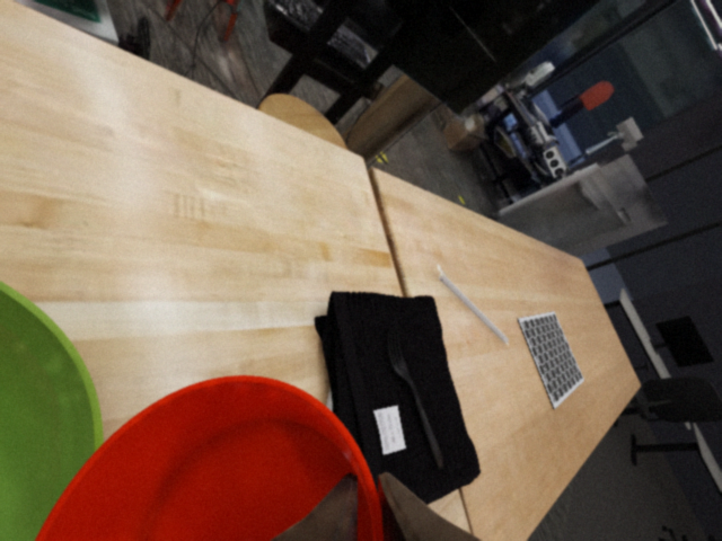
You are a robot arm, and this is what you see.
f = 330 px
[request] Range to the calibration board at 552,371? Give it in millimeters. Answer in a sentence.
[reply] The camera is separated from the calibration board at 552,371 by 781 millimeters.
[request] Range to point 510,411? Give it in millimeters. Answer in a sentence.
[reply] The camera is separated from point 510,411 by 580 millimeters.
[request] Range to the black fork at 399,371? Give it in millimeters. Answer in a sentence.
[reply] The camera is separated from the black fork at 399,371 by 369 millimeters.
